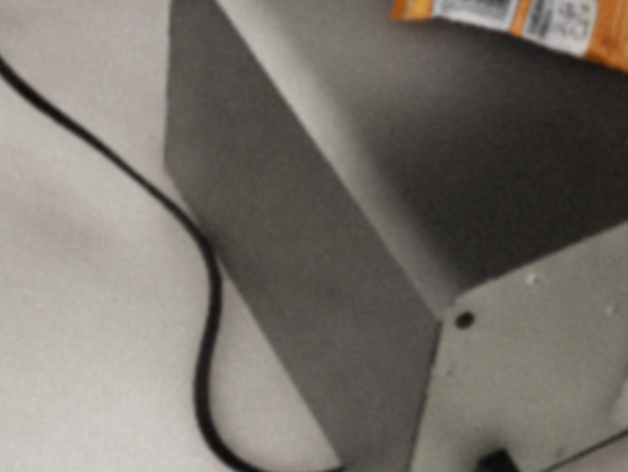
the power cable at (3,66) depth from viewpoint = 28.1 inches.
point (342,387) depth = 22.4 inches.
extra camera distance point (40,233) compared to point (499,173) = 9.1 inches.
